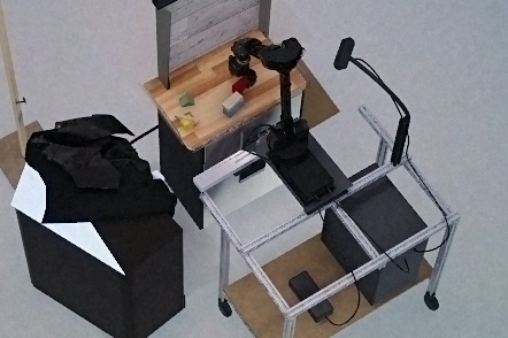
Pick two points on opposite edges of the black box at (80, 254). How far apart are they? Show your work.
Real size ≈ 49.7 cm
Opposite edges: (20, 233), (183, 290)
Apparent size = √((183 − 20)² + (290 − 233)²) = 173 px
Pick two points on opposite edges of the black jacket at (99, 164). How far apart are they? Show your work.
Real size ≈ 30.9 cm
Opposite edges: (96, 113), (103, 221)
Apparent size = √((103 − 96)² + (221 − 113)²) = 108 px
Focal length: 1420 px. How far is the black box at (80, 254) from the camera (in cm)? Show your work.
Depth = focal length × real size / apparent size = 1420 × 49.7 / 173 = 407.9 cm
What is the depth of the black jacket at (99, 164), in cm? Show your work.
Depth = focal length × real size / apparent size = 1420 × 30.9 / 108 = 406.3 cm
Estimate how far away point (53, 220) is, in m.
3.788
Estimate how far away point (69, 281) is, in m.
3.998
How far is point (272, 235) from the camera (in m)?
3.695
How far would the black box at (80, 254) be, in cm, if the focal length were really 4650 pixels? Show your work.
Depth = focal length × real size / apparent size = 4650 × 49.7 / 173 = 1335.9 cm
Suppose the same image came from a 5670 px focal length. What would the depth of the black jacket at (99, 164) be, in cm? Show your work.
Depth = focal length × real size / apparent size = 5670 × 30.9 / 108 = 1622.2 cm
